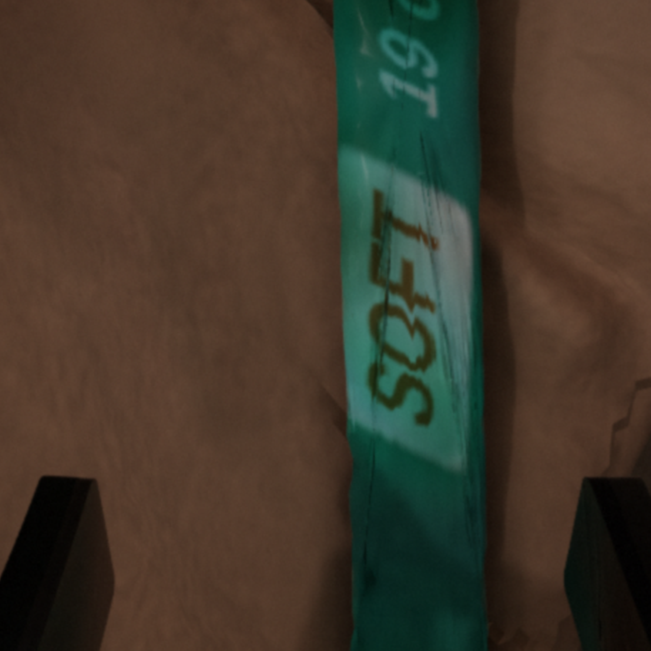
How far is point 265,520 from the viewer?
0.670 feet

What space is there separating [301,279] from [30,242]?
62 millimetres

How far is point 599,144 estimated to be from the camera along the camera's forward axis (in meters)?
0.189

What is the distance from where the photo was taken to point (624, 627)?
0.101m

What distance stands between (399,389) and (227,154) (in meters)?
0.073

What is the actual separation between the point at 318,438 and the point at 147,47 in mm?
101

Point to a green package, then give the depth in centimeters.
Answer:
[395, 482], 18.3 centimeters

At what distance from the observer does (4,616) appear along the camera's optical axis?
0.315ft

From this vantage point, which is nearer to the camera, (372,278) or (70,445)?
(372,278)

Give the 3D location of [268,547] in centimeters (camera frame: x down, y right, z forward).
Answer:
(5.0, -1.3, 20.4)

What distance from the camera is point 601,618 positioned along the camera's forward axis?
0.108 m

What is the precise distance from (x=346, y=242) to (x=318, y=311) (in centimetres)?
3.8

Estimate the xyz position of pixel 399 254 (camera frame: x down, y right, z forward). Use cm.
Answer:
(-1.4, 1.4, 17.5)

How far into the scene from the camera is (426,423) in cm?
18.1

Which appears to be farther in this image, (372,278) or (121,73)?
(121,73)

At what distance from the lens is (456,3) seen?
170 millimetres

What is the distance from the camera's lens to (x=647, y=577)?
10.1cm
